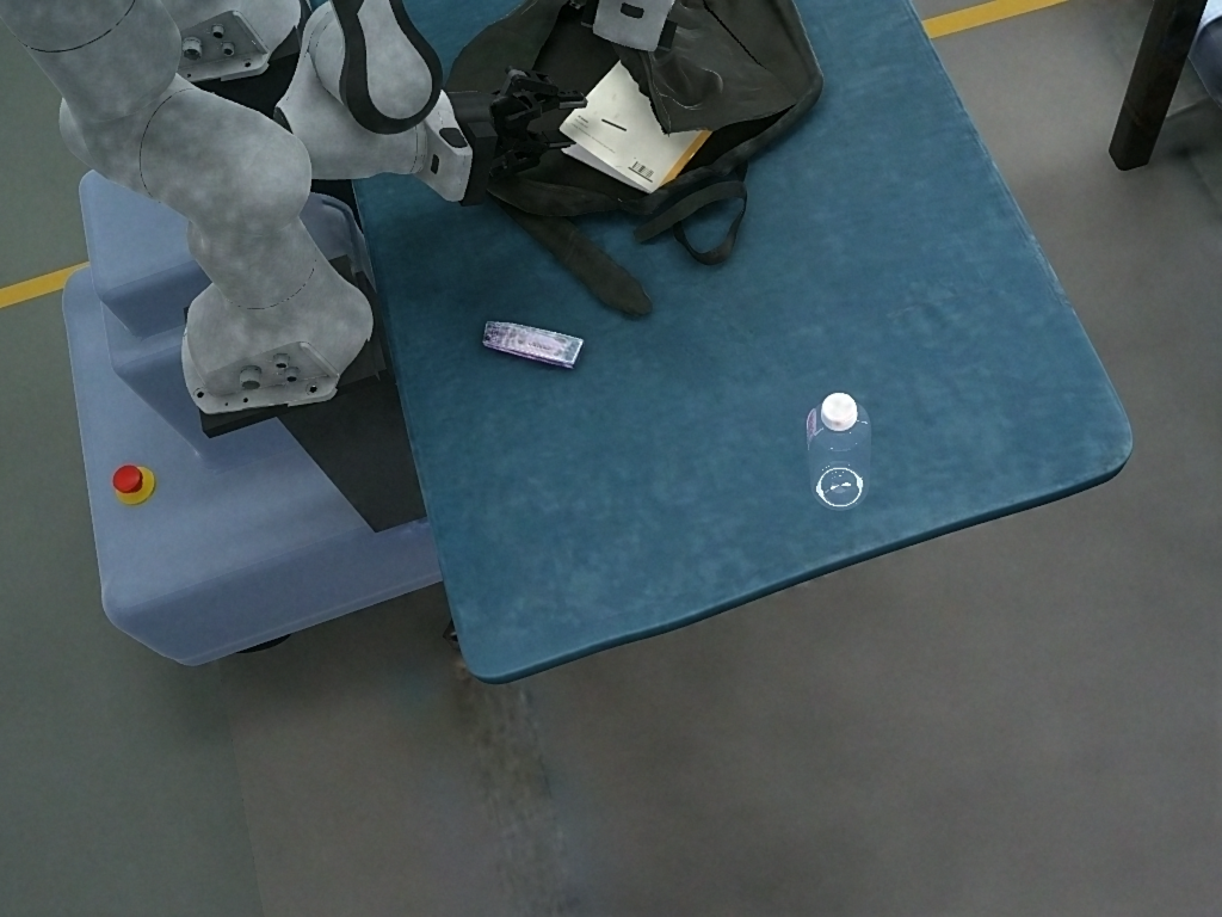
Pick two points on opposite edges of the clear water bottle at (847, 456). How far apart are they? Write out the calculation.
Actual span ≈ 5.8 cm
Edge pixels: (809, 456), (870, 456)
Apparent span = 870 - 809 = 61 px
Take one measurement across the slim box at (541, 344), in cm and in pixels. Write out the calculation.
Actual span ≈ 11.5 cm
Edge pixels: (484, 330), (581, 354)
Apparent span = sqrt((581 - 484)^2 + (354 - 330)^2) = 100 px
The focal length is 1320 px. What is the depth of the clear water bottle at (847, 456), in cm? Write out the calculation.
Depth = focal length * actual span / apparent span = 1320 * 5.8 / 61 = 125.5 cm
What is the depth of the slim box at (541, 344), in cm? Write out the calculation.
Depth = focal length * actual span / apparent span = 1320 * 11.5 / 100 = 151.8 cm
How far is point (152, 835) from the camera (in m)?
2.112
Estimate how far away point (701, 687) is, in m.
2.076
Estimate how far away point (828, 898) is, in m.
1.917
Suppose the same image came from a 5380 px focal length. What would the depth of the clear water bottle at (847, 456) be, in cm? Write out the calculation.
Depth = focal length * actual span / apparent span = 5380 * 5.8 / 61 = 511.5 cm
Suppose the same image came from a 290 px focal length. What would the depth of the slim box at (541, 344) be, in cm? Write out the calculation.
Depth = focal length * actual span / apparent span = 290 * 11.5 / 100 = 33.4 cm
